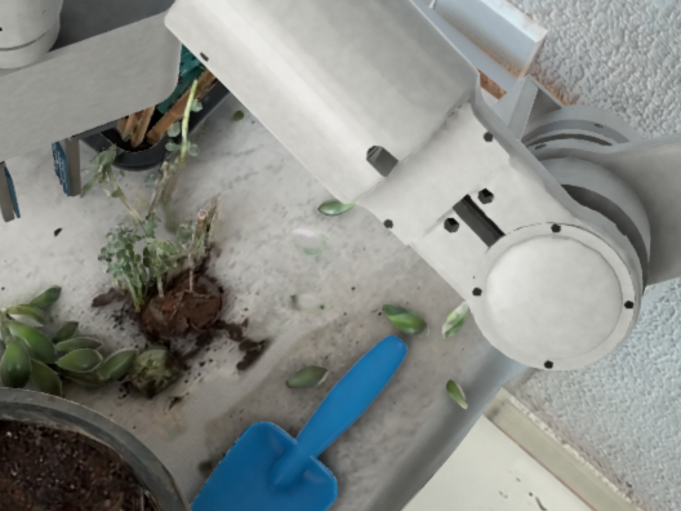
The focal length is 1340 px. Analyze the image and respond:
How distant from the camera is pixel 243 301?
920mm

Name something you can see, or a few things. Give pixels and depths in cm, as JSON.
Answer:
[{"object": "uprooted succulent", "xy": [165, 312], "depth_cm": 88.5}, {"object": "blue plastic trowel", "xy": [254, 466], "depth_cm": 87.8}, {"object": "plump loose leaf", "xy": [401, 318], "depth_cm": 92.2}, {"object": "green succulent cutting", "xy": [146, 378], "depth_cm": 88.5}]

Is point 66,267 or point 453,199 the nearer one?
point 453,199

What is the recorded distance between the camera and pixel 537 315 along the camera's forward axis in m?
0.502

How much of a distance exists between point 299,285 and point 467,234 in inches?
17.19

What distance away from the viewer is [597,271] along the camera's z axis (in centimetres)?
49.0

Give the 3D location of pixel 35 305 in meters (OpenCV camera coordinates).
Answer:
(-0.203, 0.033, 0.898)

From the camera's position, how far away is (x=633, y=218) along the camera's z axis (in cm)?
51.7

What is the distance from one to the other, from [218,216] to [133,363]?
0.403 feet

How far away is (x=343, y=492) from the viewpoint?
2.893 feet

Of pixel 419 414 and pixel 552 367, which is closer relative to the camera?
pixel 552 367

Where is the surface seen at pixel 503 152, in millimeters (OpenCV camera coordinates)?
(59, -37, 482)

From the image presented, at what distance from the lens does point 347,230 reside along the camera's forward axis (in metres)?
0.947

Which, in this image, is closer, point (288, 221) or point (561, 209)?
point (561, 209)

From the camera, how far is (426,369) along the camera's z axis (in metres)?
0.916

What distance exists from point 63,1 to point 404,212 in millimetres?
199

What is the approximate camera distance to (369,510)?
891mm

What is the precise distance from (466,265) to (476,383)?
0.438 metres
